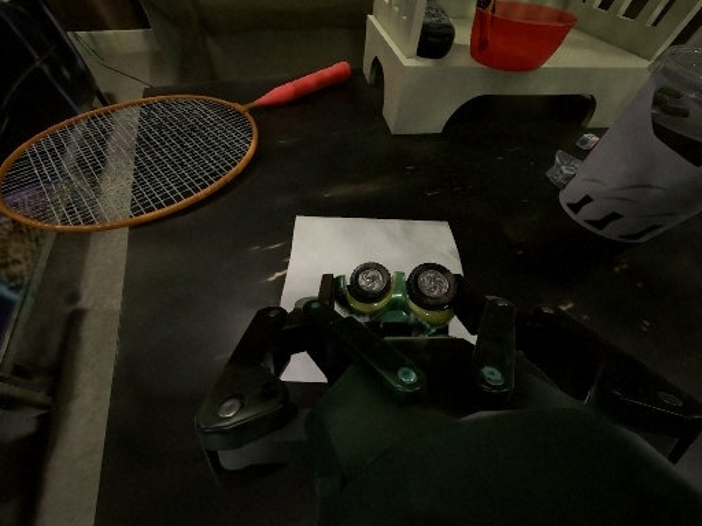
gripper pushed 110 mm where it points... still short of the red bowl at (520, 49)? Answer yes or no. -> yes
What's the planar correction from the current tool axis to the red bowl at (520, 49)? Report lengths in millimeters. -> In the wrist camera view, aligning the jaws with the red bowl at (520, 49) takes a move of 178 mm right and 202 mm up.
